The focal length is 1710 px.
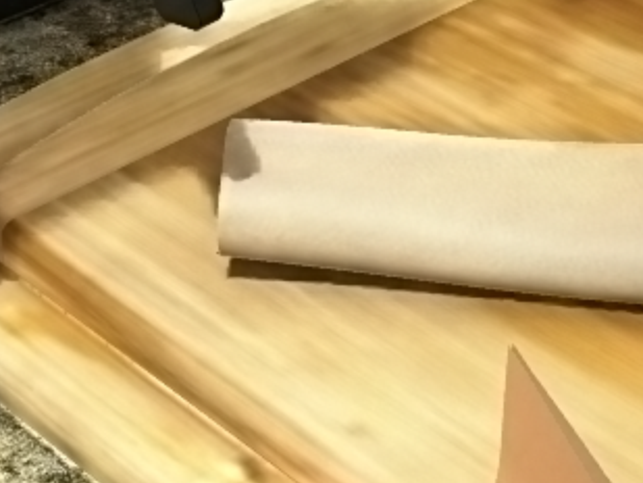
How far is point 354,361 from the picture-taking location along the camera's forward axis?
45.1 cm

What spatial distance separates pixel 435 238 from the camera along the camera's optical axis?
457 millimetres

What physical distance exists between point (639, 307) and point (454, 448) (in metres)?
0.079

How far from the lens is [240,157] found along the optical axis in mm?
463

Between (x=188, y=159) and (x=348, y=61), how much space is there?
79mm

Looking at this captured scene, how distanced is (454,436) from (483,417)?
11 mm

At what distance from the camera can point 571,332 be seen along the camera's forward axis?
0.461 metres

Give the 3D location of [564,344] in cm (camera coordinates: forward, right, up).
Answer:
(45.7, 6.5, -2.8)

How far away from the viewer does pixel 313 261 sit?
464 mm

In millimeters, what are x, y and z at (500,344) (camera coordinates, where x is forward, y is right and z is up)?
(457, 48, -28)

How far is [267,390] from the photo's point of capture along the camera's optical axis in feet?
1.448

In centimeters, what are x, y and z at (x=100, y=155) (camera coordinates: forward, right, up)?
(53.2, -6.8, 2.7)

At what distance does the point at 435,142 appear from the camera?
47.9cm

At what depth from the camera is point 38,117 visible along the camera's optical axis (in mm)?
583

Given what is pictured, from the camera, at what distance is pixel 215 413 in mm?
451
